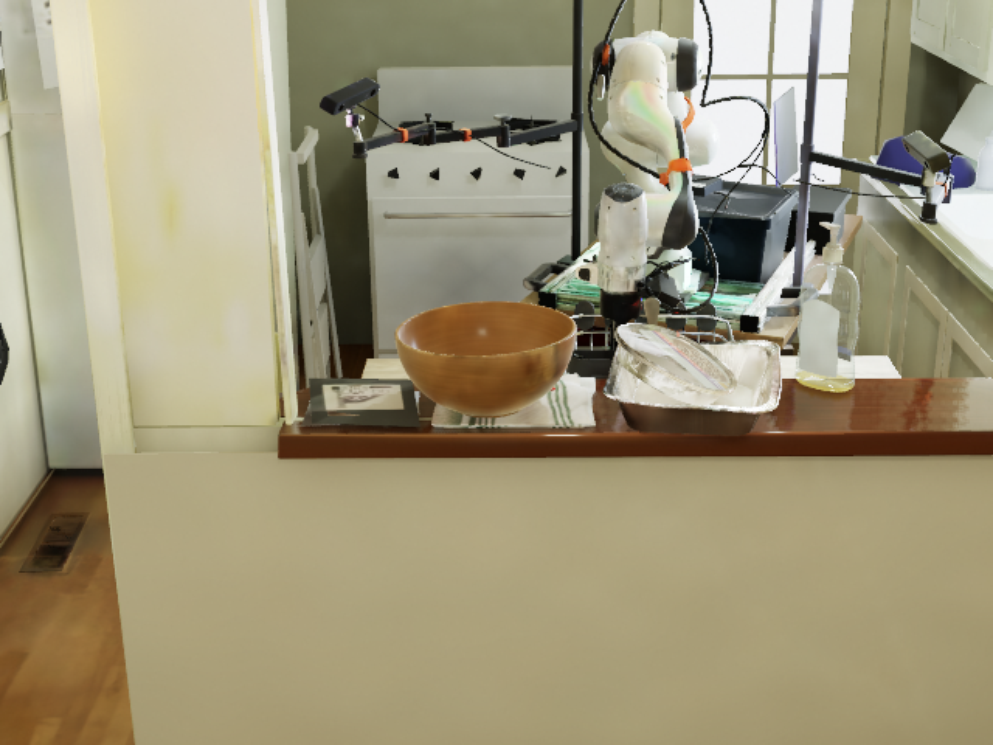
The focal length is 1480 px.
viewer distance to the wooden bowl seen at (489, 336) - 2.4 m.
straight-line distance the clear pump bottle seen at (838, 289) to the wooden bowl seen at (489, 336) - 0.6 m.
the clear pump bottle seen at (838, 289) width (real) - 0.1 m.
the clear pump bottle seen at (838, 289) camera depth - 2.3 m.
